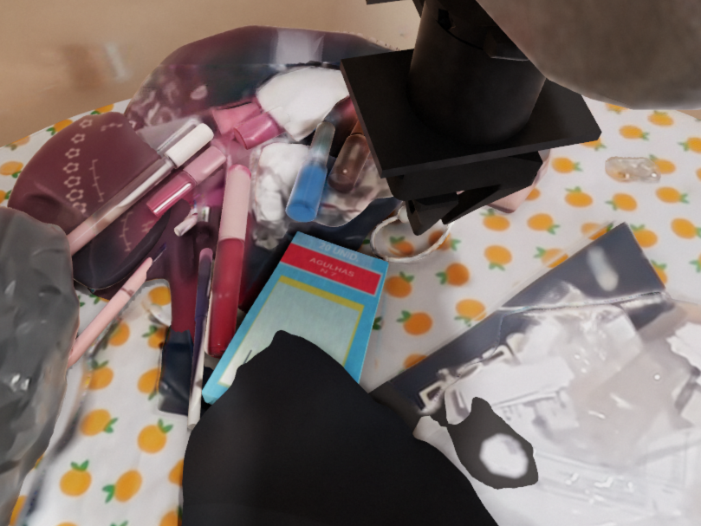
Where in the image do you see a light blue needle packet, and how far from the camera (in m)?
(319,298), 0.502 m

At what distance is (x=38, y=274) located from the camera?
0.481 metres

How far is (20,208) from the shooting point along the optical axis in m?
0.547

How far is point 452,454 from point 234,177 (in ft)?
0.727

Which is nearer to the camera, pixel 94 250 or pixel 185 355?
pixel 185 355

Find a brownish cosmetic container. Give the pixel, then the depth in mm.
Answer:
(353, 166), 543 mm

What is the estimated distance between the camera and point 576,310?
49.4 cm

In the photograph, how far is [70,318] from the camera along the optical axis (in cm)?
46.9

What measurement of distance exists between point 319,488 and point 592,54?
0.280 meters

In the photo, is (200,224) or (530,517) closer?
(530,517)

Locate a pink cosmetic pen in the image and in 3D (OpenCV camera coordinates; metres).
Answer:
(112, 308), at (-0.150, 0.028, 0.517)

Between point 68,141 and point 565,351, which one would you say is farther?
point 68,141

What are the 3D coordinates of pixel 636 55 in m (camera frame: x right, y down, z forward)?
(0.051, -0.037, 0.151)

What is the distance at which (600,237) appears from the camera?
549mm

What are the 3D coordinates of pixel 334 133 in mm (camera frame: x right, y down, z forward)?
(-12, -90, 575)

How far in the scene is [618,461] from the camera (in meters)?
0.429

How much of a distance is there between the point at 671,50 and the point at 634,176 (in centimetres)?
47.5

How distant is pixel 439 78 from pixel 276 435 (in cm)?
20.0

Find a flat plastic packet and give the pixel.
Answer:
(590,282)

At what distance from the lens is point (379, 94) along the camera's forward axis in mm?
368

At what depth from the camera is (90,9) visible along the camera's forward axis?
1184 mm
